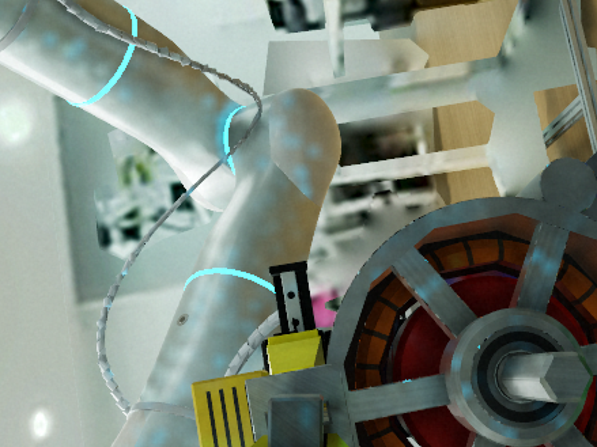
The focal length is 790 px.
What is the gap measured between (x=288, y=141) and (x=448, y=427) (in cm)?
56.2

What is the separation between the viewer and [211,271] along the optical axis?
0.690 m

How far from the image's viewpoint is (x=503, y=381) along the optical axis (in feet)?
0.617

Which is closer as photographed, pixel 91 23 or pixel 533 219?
pixel 533 219

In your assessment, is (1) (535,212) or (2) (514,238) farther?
(2) (514,238)

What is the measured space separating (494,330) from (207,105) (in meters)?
0.630

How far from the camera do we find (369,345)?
225 millimetres

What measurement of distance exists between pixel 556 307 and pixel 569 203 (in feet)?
0.109

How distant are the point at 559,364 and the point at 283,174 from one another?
0.607 m

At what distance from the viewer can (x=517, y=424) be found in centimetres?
18.9

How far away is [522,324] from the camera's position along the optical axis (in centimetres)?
19.4

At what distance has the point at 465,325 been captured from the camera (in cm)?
20.6

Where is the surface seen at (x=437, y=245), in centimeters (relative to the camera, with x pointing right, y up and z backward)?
(4.2, -0.7, -23.8)

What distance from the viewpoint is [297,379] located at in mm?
205

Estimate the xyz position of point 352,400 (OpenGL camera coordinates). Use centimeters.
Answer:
(1.4, -4.6, -20.4)

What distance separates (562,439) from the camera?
0.654ft

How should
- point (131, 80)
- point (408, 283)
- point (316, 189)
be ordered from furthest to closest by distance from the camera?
point (316, 189) → point (131, 80) → point (408, 283)

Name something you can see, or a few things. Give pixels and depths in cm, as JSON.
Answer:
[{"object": "metal shaft", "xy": [551, 370], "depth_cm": 15.4}]
